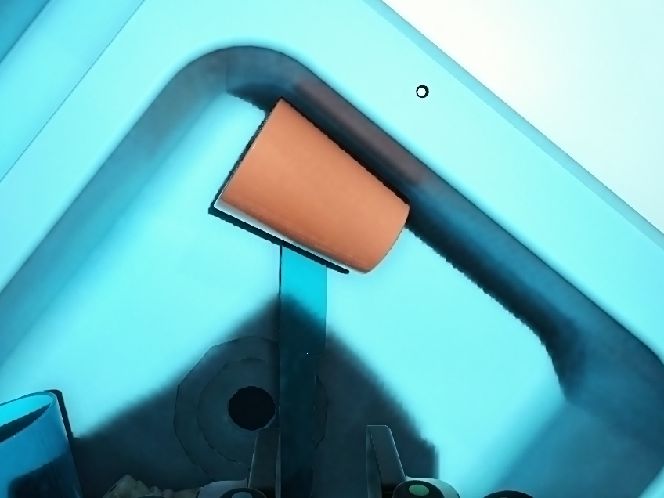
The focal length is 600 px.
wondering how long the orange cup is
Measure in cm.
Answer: 5.4 centimetres.
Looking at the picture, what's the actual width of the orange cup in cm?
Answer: 3.5 centimetres.
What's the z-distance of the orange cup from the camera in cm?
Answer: 17.8 centimetres.
